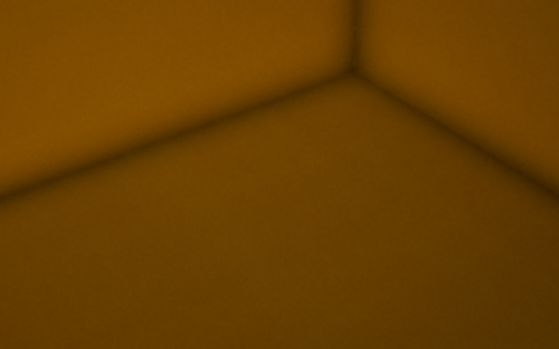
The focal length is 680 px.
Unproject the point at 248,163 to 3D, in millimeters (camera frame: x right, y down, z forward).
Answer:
(-14, -5, 306)

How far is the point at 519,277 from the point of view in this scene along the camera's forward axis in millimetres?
249

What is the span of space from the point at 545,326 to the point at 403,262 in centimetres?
4.9

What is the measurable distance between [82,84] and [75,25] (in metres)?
0.027

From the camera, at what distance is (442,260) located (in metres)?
0.256

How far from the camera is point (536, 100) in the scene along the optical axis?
0.277 m

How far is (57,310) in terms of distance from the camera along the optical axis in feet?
0.778

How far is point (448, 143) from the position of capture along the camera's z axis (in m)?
0.314

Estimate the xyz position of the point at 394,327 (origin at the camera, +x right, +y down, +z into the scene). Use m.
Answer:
(0.037, 0.050, 0.232)

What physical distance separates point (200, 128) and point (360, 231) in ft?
0.335

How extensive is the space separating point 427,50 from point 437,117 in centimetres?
3.3

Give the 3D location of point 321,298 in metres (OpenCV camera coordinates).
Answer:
(0.014, 0.043, 0.242)

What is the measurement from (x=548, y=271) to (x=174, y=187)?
0.483ft

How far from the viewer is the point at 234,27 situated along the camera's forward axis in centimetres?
31.3

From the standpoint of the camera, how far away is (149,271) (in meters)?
0.252

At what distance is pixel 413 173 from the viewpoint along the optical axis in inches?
11.72

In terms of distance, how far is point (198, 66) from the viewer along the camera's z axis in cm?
31.3
